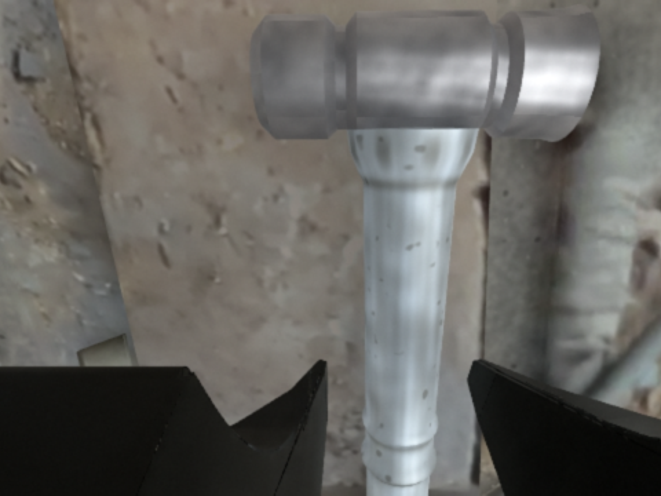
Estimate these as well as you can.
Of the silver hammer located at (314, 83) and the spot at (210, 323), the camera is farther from the spot at (210, 323).
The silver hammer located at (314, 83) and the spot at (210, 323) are 10.9 centimetres apart.
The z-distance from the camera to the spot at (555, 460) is 8.1 centimetres.
